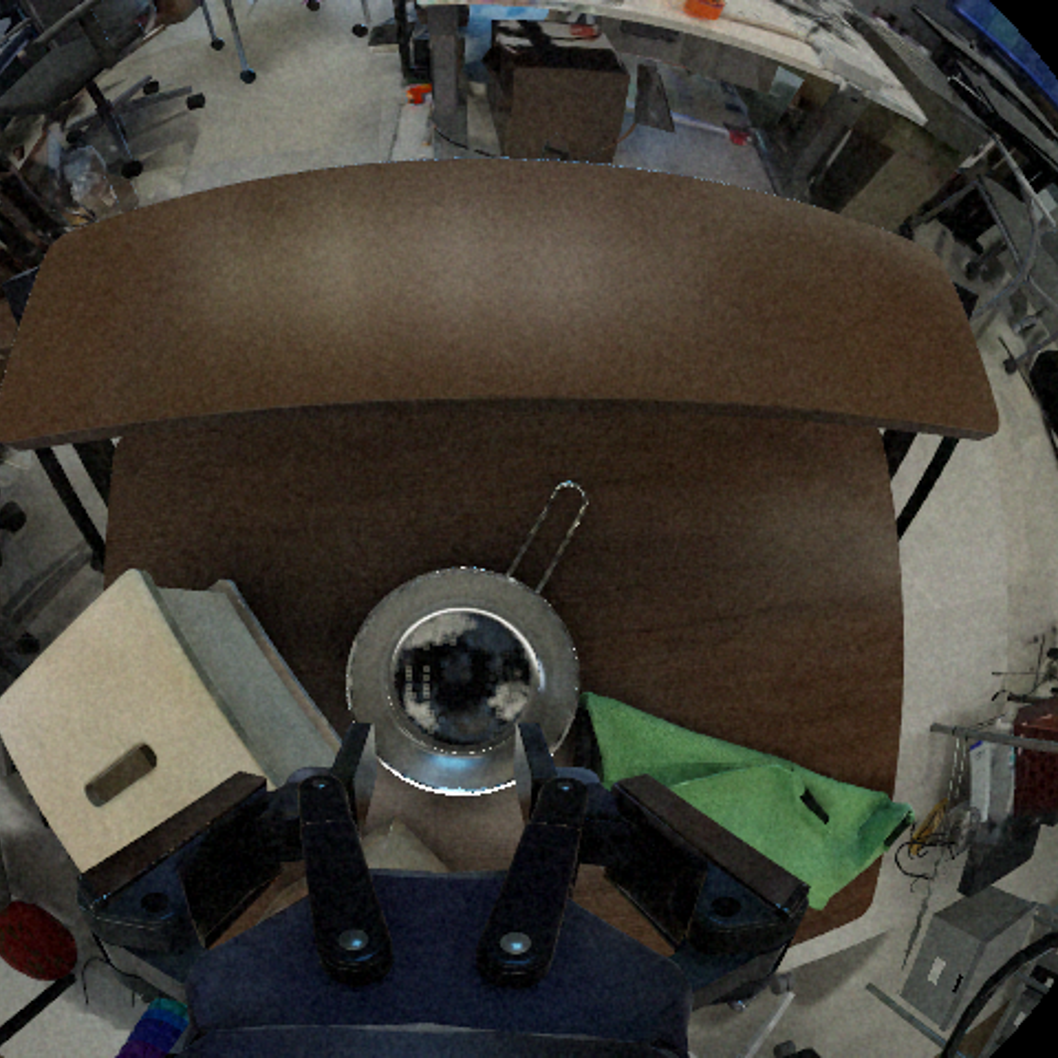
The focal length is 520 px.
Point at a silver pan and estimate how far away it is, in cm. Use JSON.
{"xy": [519, 657], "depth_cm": 31.2}
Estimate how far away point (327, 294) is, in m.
0.21
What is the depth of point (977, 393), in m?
0.21
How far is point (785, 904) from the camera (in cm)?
6.1
